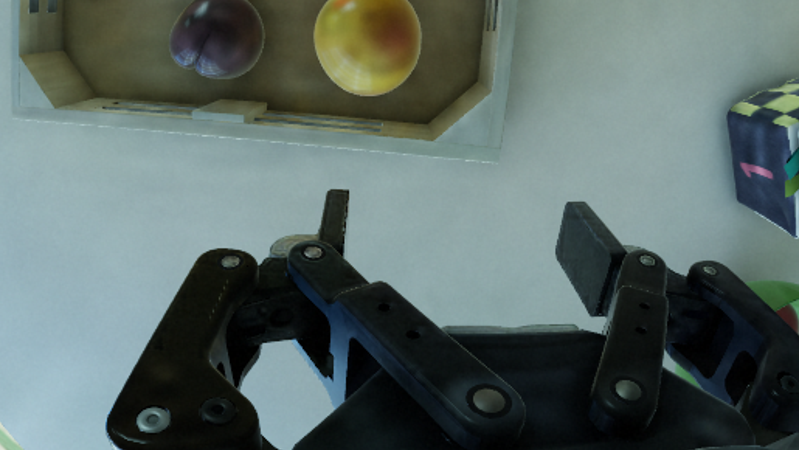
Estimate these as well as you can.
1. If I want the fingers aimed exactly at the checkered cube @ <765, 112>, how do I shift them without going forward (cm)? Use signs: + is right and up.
(22.3, 1.6)
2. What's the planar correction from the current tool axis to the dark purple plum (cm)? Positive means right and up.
(-11.5, 5.4)
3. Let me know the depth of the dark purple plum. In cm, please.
25.1
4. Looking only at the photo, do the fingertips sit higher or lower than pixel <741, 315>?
higher
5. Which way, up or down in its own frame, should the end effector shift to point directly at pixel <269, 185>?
down
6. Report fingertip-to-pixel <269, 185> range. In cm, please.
18.7
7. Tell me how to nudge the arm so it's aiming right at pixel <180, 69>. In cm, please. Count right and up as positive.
(-15.1, 2.3)
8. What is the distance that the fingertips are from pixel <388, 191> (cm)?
15.8
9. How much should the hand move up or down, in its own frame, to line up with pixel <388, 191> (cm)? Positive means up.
-5.7
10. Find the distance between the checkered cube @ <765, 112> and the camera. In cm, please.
25.5
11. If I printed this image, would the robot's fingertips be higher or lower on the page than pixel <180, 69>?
lower
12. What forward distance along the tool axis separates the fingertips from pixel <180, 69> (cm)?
15.7
